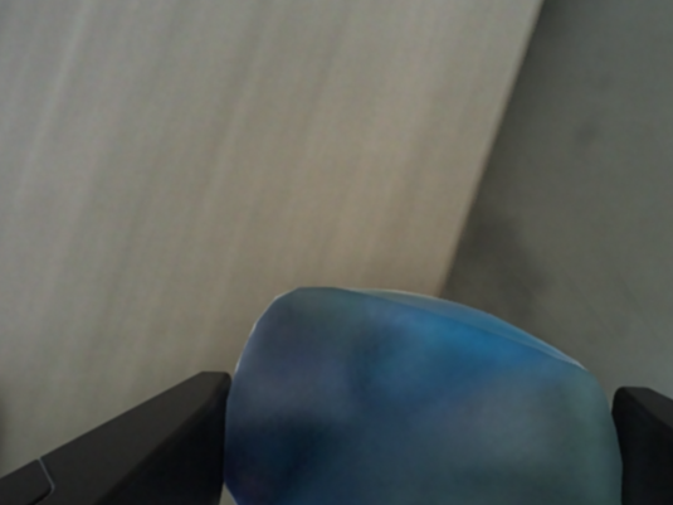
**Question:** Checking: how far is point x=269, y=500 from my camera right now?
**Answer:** Approximately 0.102 meters

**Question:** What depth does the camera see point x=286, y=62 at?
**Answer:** Approximately 0.159 meters

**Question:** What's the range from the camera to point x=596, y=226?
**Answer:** Approximately 0.183 meters

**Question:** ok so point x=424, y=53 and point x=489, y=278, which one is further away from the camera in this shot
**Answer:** Point x=489, y=278

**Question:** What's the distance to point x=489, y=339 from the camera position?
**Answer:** Approximately 0.102 meters

